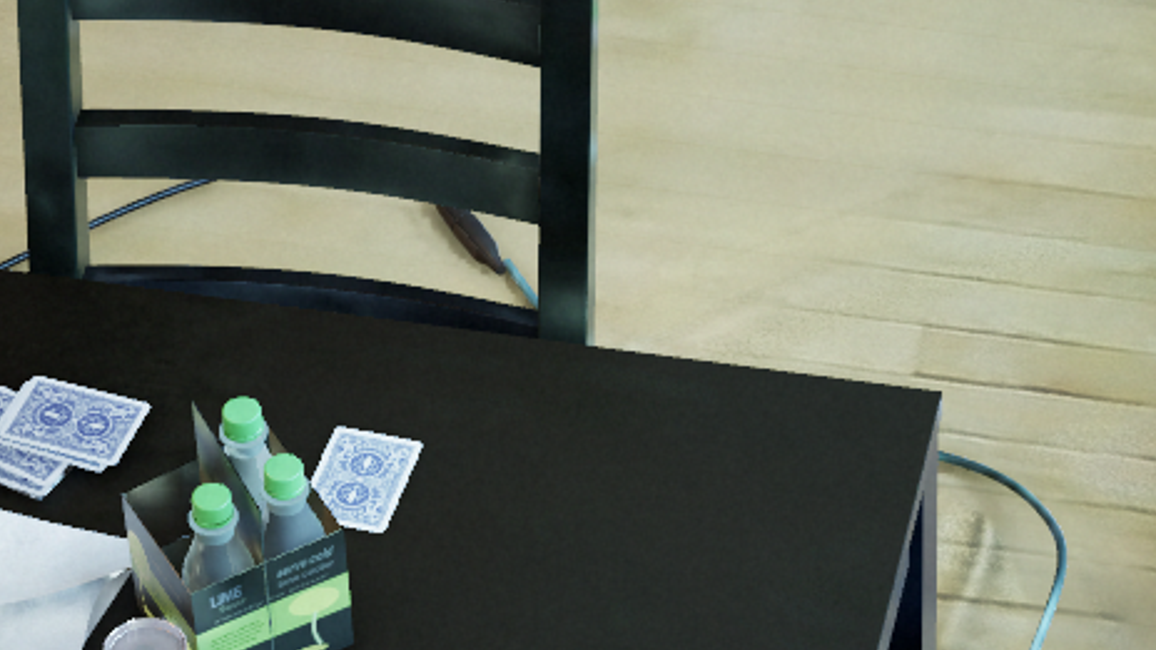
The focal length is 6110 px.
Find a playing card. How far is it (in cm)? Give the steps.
Location: (78, 424)
Edges: (14, 405), (134, 435)
Span in the image = sqrt((134 - 14)^2 + (435 - 405)^2) = 124 px
True span ≈ 8.9 cm
Distance from the camera = focal length * true span / span in the image = 6110 * 8.9 / 124 = 438.5 cm
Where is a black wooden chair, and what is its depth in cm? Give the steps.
Location: (225, 148)
Edges: (20, 73), (597, 128)
Span in the image = sqrt((597 - 20)^2 + (128 - 73)^2) = 580 px
True span ≈ 40.6 cm
Distance from the camera = focal length * true span / span in the image = 6110 * 40.6 / 580 = 427.7 cm
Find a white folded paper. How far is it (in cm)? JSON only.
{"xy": [23, 646], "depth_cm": 403.8}
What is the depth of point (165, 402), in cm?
420.7
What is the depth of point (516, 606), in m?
4.059
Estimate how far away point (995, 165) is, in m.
5.454
